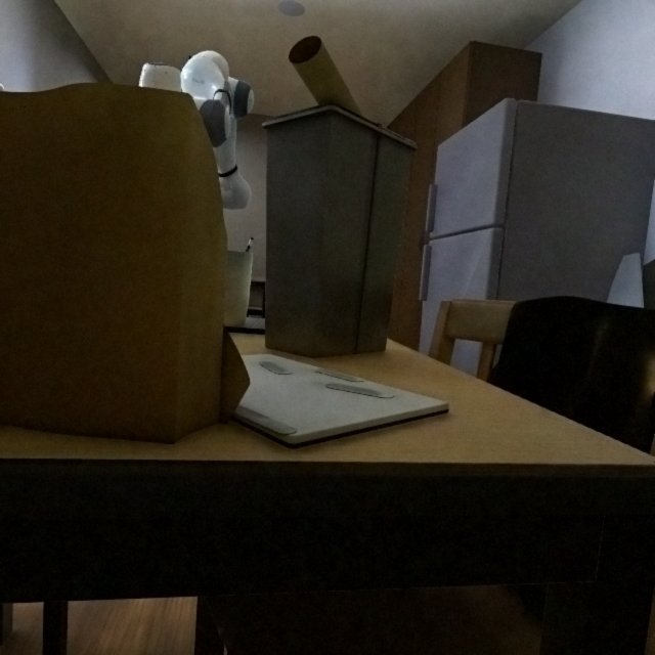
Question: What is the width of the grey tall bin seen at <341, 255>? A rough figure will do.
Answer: 9 inches

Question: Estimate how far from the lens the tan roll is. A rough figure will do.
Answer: 24 inches

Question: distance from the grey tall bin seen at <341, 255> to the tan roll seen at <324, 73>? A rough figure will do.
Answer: 10 inches

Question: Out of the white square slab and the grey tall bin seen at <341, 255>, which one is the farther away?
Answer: the grey tall bin

